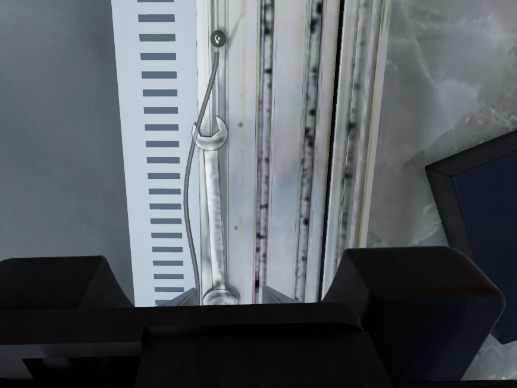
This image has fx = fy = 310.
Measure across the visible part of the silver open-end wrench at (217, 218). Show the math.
Physical size ≈ 12.3 cm
Edge pixels: (214, 133), (220, 302)
Apparent size = √((220 − 214)² + (302 − 133)²) = 169 px
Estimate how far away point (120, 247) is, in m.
0.232
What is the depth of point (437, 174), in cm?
19.5
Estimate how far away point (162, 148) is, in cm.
20.4
